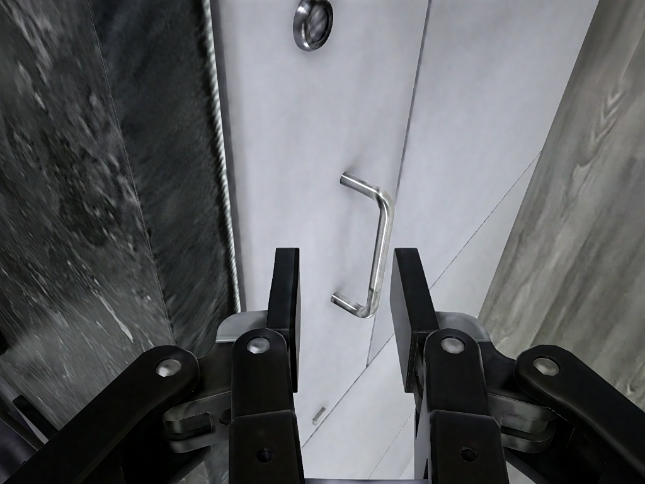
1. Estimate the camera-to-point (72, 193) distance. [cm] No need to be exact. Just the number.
19
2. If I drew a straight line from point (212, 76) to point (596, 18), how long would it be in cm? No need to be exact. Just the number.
84
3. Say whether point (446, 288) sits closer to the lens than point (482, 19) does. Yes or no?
no
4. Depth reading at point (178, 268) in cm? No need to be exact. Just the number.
19
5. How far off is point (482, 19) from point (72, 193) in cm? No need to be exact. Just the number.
31
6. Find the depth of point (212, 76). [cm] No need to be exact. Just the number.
16
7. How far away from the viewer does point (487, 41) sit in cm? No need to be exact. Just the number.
39
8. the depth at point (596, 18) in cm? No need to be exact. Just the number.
80
